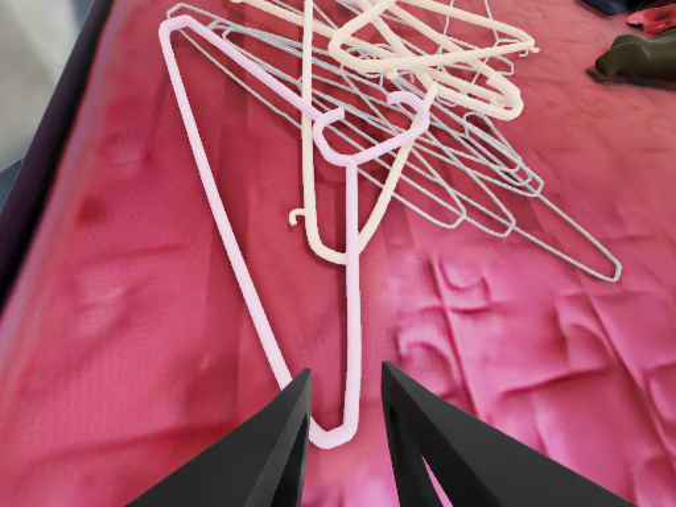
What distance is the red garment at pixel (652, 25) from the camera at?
roughly 17.3 inches

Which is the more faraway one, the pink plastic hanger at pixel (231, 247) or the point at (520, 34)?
the point at (520, 34)

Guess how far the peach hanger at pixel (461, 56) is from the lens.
roughly 10.4 inches

